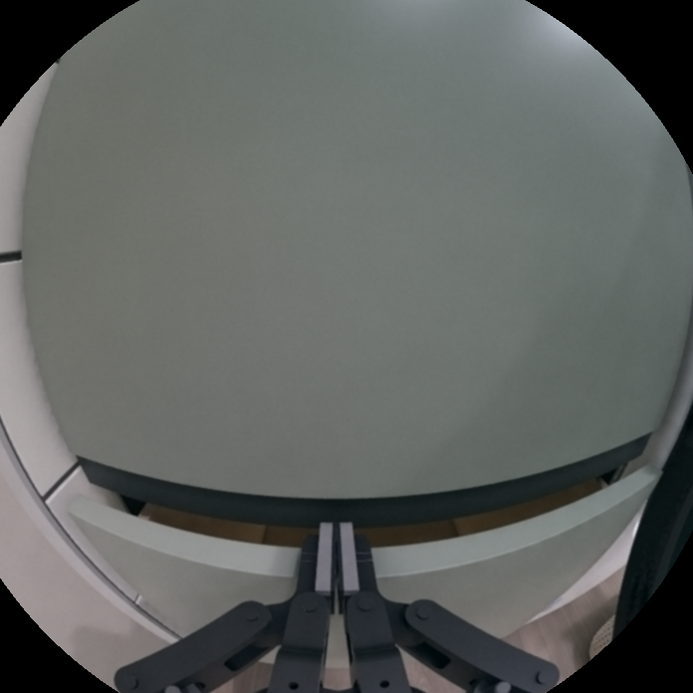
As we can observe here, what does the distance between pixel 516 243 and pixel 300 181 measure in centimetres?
7.6

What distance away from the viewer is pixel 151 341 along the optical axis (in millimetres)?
86

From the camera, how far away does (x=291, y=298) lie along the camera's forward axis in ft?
0.276

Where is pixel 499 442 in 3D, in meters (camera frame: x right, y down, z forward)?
(0.068, 0.042, 0.105)

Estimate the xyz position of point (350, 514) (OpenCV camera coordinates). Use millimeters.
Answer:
(3, 82, 118)

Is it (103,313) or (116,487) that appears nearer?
(103,313)

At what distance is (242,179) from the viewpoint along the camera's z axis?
7.2cm

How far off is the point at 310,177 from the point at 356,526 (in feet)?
0.501

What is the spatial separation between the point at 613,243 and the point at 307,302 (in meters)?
0.142

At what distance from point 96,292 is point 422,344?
130 mm

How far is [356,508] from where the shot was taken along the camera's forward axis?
0.117 meters

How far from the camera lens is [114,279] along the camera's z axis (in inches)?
3.07

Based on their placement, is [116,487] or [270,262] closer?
[270,262]

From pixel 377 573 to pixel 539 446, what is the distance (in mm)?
97

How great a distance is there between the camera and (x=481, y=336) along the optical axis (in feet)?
0.296

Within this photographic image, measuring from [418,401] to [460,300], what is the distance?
3.9 centimetres

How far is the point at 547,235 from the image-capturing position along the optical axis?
0.080 metres

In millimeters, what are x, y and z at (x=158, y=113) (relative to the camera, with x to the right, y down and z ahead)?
(-69, -89, 60)

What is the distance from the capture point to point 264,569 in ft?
0.307

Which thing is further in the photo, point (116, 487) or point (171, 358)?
point (116, 487)

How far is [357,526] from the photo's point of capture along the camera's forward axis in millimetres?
122
